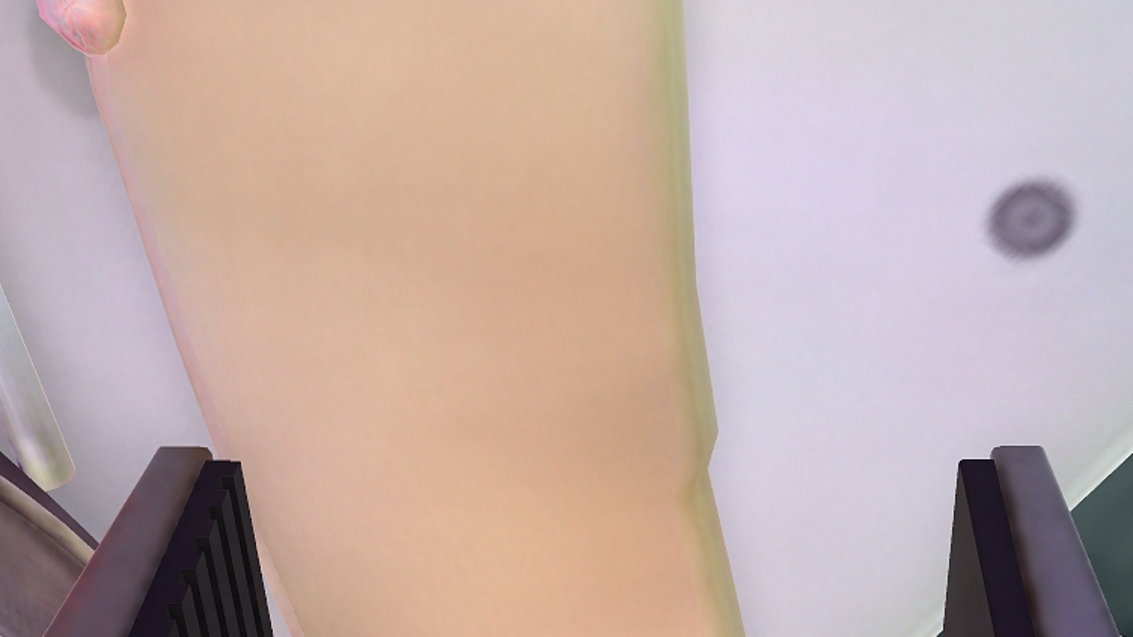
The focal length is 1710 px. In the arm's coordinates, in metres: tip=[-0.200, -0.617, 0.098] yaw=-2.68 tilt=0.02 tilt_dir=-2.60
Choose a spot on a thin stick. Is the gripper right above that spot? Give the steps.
Thin stick: pixel (33, 434)
Spot straight below the gripper: (615, 389)
Offset right in the image ≈ -0.061 m
Offset up in the image ≈ -0.005 m
Image right, in the arm's axes = (cos(yaw), sin(yaw)) = (cos(-2.68), sin(-2.68)) = (-0.895, -0.445)
Image up, in the arm's axes = (-sin(yaw), cos(yaw)) = (0.445, -0.895)
Move = offset right × image right + offset up × image up = -0.061 × (-0.895, -0.445) + (-0.005) × (0.445, -0.895) = (0.052, 0.032) m
New position = tip + move = (-0.200, -0.617) + (0.052, 0.032) = (-0.148, -0.585) m
Length of the move = √(0.052² + 0.032²) = 0.061 m
Lined up (within 0.02 m)? 0.061 ≥ 0.02, so no
